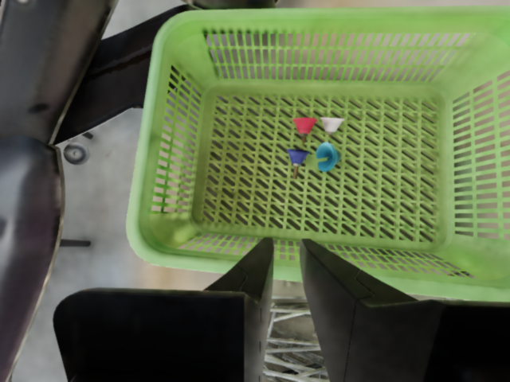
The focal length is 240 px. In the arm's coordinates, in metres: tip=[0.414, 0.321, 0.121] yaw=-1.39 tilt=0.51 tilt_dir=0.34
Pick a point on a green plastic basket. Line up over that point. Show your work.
Green plastic basket: pixel (162, 244)
Going straight down, the gripper lands at: (284, 248)
Gap right in the image ≈ -0.087 m
Gap up in the image ≈ 0.001 m
Image right, in the arm's axes = (cos(yaw), sin(yaw)) = (cos(-1.39), sin(-1.39)) = (0.180, -0.984)
Image up, in the arm's axes = (-sin(yaw), cos(yaw)) = (0.984, 0.180)
Move = gap right × image right + gap up × image up = -0.087 × (0.180, -0.984) + 0.001 × (0.984, 0.180) = (-0.015, 0.086) m
Target = tip + move = (0.414, 0.321) + (-0.015, 0.086) = (0.399, 0.407) m
Length of the move = √((-0.015)² + 0.086²) = 0.087 m
Lined up already (within 0.02 m)? 0.087 ≥ 0.02, so no
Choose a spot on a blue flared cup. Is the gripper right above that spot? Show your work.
Blue flared cup: pixel (333, 160)
Going straight down, the gripper lands at: (284, 248)
Gap right in the image ≈ 0.042 m
Gap up in the image ≈ 0.074 m
Image right, in the arm's axes = (cos(yaw), sin(yaw)) = (cos(-1.39), sin(-1.39)) = (0.180, -0.984)
Image up, in the arm's axes = (-sin(yaw), cos(yaw)) = (0.984, 0.180)
Move = gap right × image right + gap up × image up = 0.042 × (0.180, -0.984) + 0.074 × (0.984, 0.180) = (0.080, -0.028) m
Target = tip + move = (0.414, 0.321) + (0.080, -0.028) = (0.494, 0.293) m
Length of the move = √(0.080² + (-0.028)²) = 0.085 m
Lined up (within 0.02 m)? 0.085 ≥ 0.02, so no
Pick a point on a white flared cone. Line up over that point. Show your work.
White flared cone: pixel (328, 123)
Going straight down, the gripper lands at: (284, 248)
Gap right in the image ≈ 0.041 m
Gap up in the image ≈ 0.111 m
Image right, in the arm's axes = (cos(yaw), sin(yaw)) = (cos(-1.39), sin(-1.39)) = (0.180, -0.984)
Image up, in the arm's axes = (-sin(yaw), cos(yaw)) = (0.984, 0.180)
Move = gap right × image right + gap up × image up = 0.041 × (0.180, -0.984) + 0.111 × (0.984, 0.180) = (0.117, -0.020) m
Target = tip + move = (0.414, 0.321) + (0.117, -0.020) = (0.531, 0.301) m
Length of the move = √(0.117² + (-0.020)²) = 0.119 m
Lined up already (within 0.02 m)? 0.119 ≥ 0.02, so no
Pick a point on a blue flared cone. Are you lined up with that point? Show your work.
Blue flared cone: pixel (300, 155)
Going straight down, the gripper lands at: (284, 248)
Gap right in the image ≈ 0.014 m
Gap up in the image ≈ 0.082 m
Image right, in the arm's axes = (cos(yaw), sin(yaw)) = (cos(-1.39), sin(-1.39)) = (0.180, -0.984)
Image up, in the arm's axes = (-sin(yaw), cos(yaw)) = (0.984, 0.180)
Move = gap right × image right + gap up × image up = 0.014 × (0.180, -0.984) + 0.082 × (0.984, 0.180) = (0.083, 0.001) m
Target = tip + move = (0.414, 0.321) + (0.083, 0.001) = (0.497, 0.322) m
Length of the move = √(0.083² + 0.001²) = 0.083 m
Lined up (within 0.02 m)? 0.083 ≥ 0.02, so no
